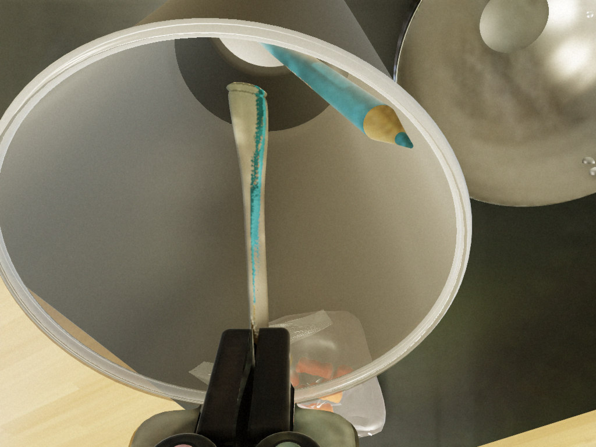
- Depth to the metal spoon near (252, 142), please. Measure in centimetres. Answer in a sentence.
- I'd say 16.7cm.
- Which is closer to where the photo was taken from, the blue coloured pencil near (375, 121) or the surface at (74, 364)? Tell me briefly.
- Looks like the blue coloured pencil near (375, 121).
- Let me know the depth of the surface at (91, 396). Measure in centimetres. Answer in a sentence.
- It's roughly 159.0cm from the lens.
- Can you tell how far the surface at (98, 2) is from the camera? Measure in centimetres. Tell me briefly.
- Around 25.3cm.
